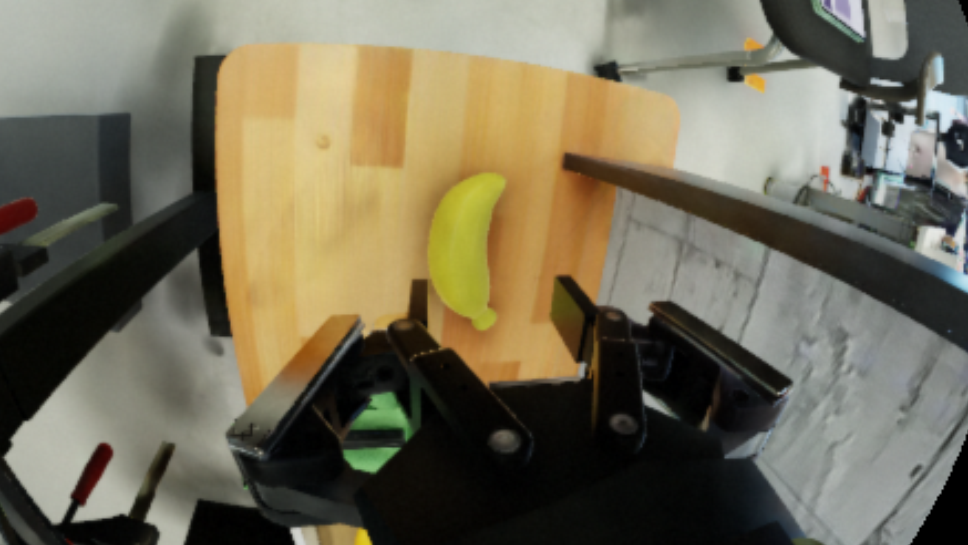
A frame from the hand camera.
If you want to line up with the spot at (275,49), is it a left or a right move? left
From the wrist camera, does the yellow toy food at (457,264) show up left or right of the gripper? left
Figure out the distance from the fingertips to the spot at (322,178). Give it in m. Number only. 0.108
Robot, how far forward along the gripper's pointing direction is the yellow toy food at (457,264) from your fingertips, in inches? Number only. 1.2
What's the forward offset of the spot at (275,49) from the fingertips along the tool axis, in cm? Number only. 4.7
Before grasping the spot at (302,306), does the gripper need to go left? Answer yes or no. yes
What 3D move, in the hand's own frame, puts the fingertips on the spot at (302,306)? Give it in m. left by 0.104; down by 0.034; forward by 0.050
